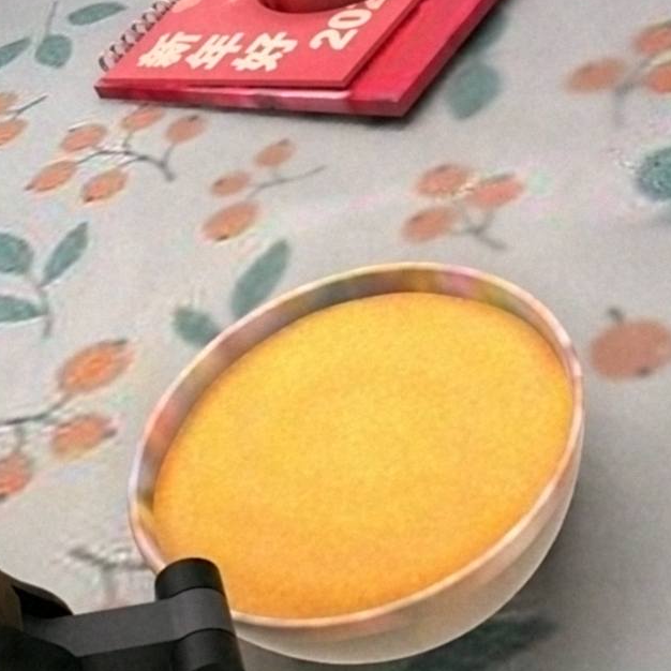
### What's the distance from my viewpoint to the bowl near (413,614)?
0.273 m.

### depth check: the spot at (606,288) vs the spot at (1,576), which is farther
That would be the spot at (606,288).

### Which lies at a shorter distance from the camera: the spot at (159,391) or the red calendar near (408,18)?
Closer: the spot at (159,391)

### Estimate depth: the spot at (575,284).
0.401 m, roughly.

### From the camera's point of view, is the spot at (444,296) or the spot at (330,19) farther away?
That would be the spot at (330,19).

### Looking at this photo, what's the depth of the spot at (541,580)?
I'd estimate 0.325 m.

